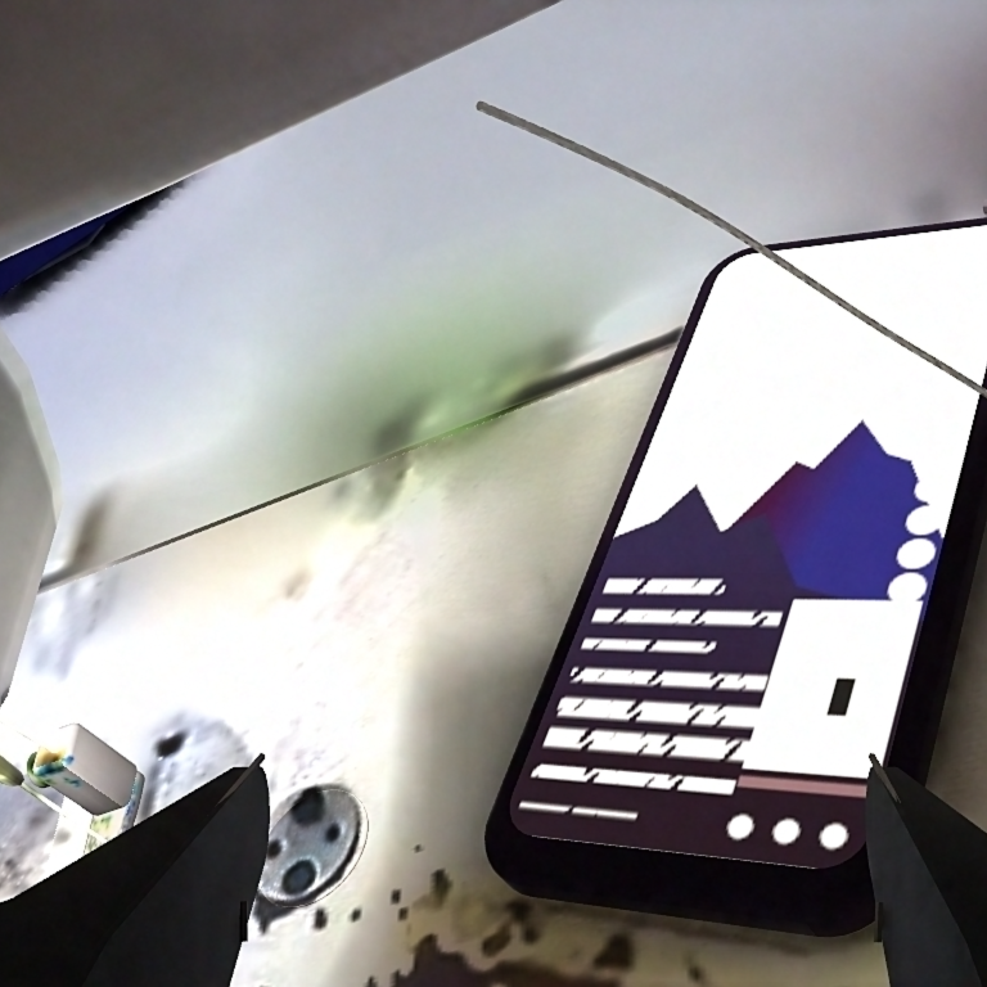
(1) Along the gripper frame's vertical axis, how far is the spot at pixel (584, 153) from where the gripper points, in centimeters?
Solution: Up: 3.7 cm.
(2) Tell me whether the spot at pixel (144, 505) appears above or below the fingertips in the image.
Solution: Above.
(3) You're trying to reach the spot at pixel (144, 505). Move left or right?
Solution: Left.
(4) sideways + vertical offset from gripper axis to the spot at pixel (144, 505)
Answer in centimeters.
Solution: Left: 12.4 cm, then down: 7.2 cm.
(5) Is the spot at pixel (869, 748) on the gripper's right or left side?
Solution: Right.
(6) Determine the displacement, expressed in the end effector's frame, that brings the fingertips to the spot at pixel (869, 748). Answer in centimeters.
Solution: Right: 4.6 cm, then down: 6.2 cm, then forward: 12.8 cm.
